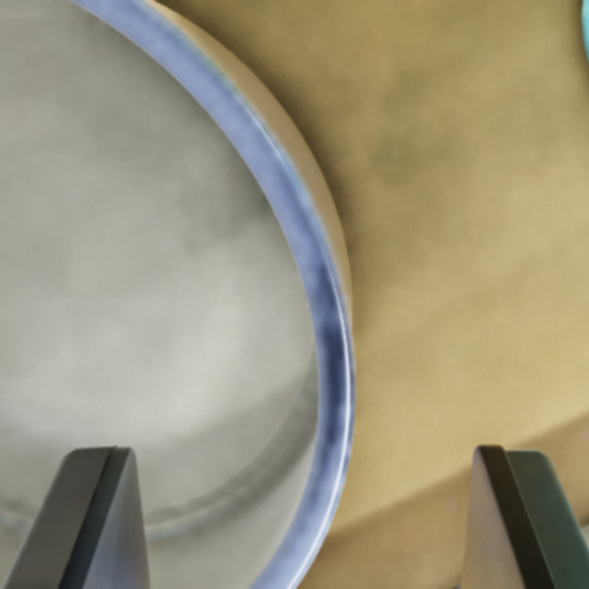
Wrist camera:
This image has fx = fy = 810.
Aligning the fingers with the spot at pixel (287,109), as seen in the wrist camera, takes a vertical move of 1.4 inches up.
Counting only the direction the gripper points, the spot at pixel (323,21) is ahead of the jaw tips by 1.5 inches.
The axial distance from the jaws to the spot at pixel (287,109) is 1.6 inches.
